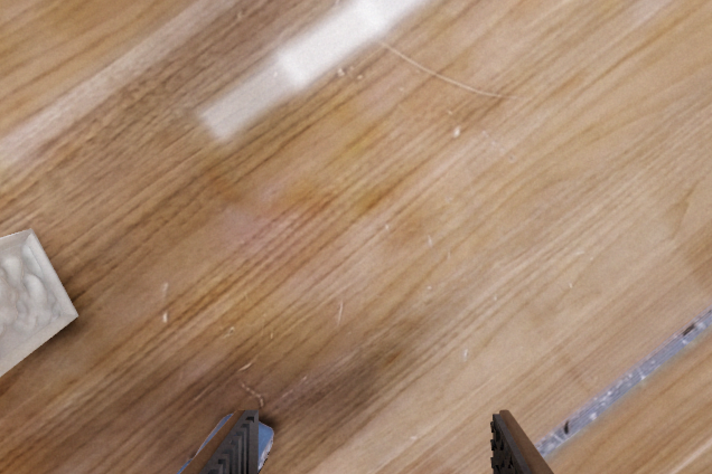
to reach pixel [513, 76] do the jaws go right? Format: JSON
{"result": true}
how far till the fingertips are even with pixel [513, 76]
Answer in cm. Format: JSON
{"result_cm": 9.7}
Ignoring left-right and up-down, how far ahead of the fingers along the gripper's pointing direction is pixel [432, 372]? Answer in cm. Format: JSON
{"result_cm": 13.1}
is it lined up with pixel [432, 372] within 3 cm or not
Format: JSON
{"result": false}
